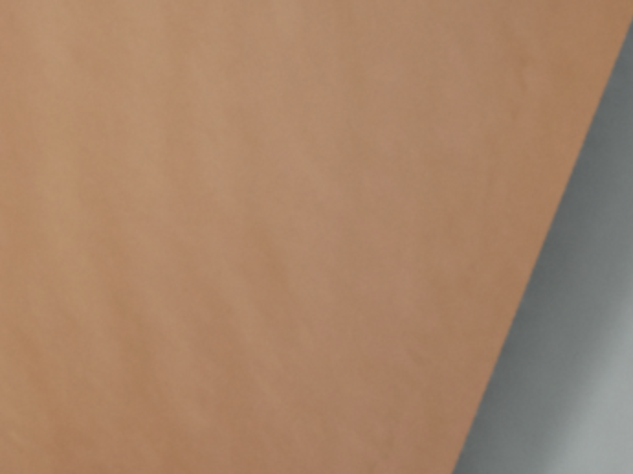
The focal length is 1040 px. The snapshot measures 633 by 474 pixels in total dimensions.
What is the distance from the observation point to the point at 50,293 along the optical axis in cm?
33.0

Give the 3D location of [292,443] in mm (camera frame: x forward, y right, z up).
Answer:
(392, -9, -78)

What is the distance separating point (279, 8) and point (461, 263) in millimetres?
115

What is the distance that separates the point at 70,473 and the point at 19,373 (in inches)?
2.05

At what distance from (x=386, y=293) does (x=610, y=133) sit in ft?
0.409

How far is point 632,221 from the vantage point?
0.407 meters

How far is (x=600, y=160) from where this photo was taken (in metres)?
0.429

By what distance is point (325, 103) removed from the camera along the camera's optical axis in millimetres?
315

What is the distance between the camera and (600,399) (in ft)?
1.375

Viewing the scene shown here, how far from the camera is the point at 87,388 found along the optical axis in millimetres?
355

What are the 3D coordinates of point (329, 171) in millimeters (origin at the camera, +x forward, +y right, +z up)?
(329, 4, 20)

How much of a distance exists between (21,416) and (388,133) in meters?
0.159

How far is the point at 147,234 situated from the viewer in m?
0.326

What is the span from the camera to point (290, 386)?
37.6 cm

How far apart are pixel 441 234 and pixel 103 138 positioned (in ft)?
0.385

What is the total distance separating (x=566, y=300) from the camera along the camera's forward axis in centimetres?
44.7

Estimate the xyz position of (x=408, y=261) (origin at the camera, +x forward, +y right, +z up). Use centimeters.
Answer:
(35.6, 3.0, -0.8)
